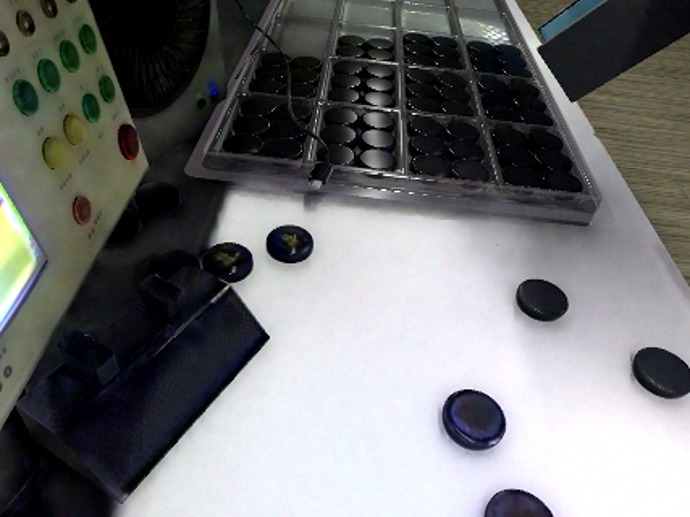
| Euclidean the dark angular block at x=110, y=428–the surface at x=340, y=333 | 0.130 metres |
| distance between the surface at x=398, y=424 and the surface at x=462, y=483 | 0.041 metres |
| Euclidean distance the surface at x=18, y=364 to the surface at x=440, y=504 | 0.186 metres |
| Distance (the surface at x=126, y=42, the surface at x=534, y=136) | 0.323 metres |
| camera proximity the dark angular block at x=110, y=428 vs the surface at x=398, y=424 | the dark angular block at x=110, y=428 |
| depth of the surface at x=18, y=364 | 0.202 metres |
